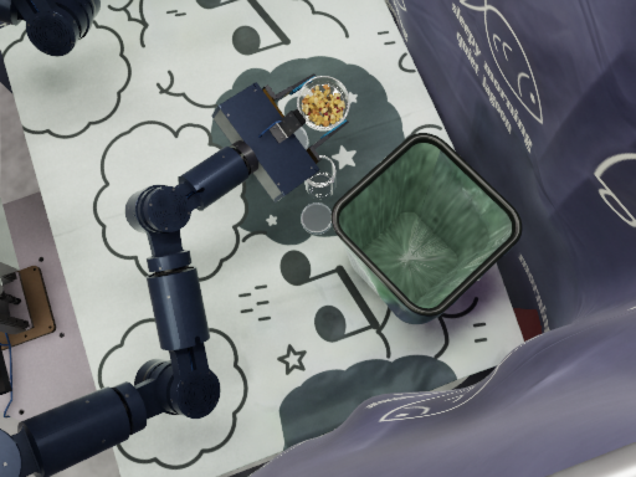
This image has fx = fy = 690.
* **the spot at <55, 44> depth (meters):** 1.0
* **estimated depth of the small clear plastic lid @ <317, 220> (meters):** 1.3
* **the spot at <276, 342> camera depth (meters):** 1.3
* **nearer of the spot at <140, 114> and the spot at <477, 219>:** spot at <477, 219>
